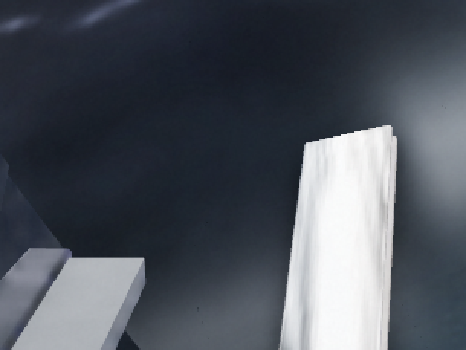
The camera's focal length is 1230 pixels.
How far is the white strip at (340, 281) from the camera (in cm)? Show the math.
Actual size ≈ 2.8 cm
Endpoints: (287, 279), (391, 284)
Size in pixels = √((391 − 287)² + (284 − 279)²) = 104 px
Depth = focal length × actual size ÷ size in pixels = 1230 × 2.8 ÷ 104 = 33.1 cm
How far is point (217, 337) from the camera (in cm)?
32.7
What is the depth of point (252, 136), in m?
0.38
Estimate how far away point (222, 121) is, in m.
0.40
